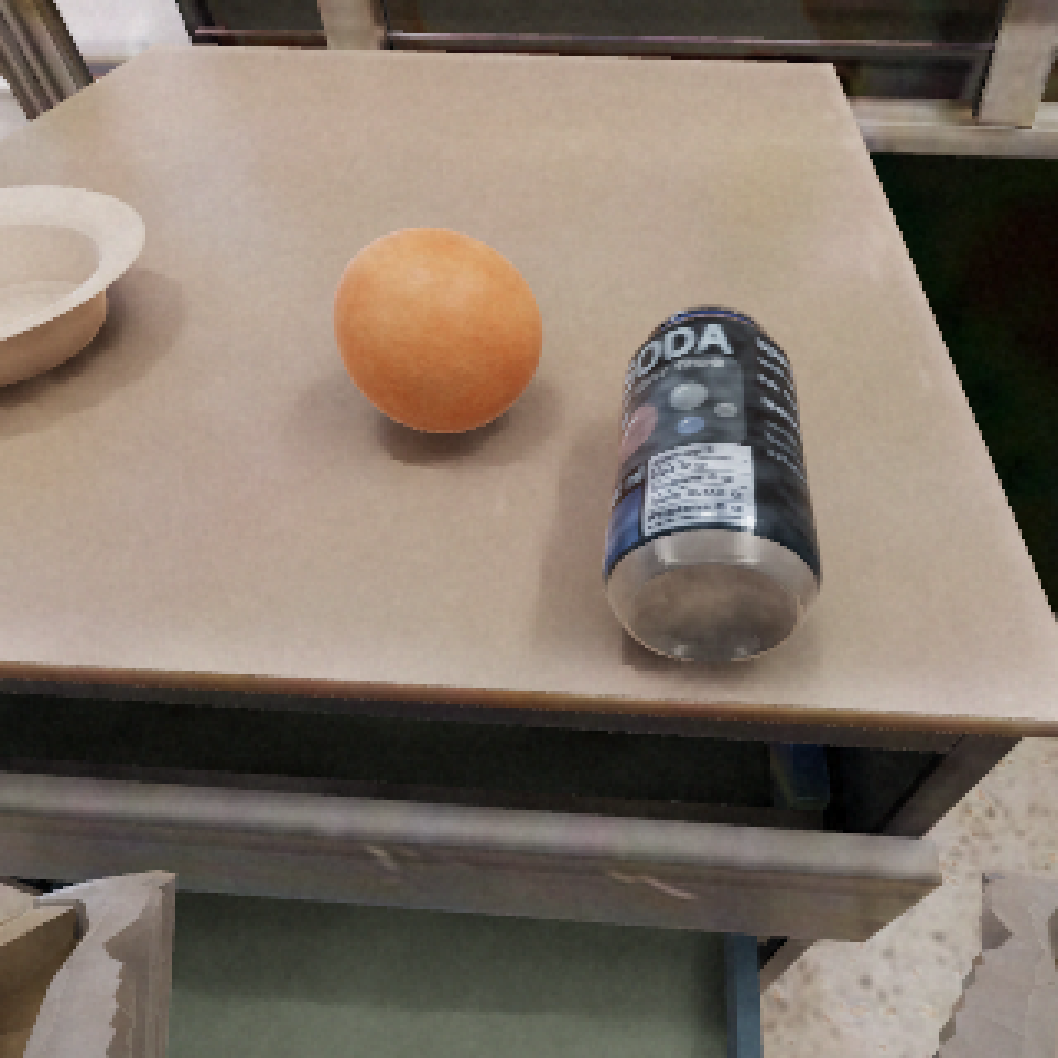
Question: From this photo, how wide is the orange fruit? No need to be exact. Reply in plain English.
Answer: 8 cm or so.

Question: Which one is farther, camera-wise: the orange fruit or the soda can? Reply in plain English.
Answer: That would be the orange fruit.

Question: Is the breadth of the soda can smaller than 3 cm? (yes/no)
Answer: No.

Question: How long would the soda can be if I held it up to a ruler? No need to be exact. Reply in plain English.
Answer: 12 cm.

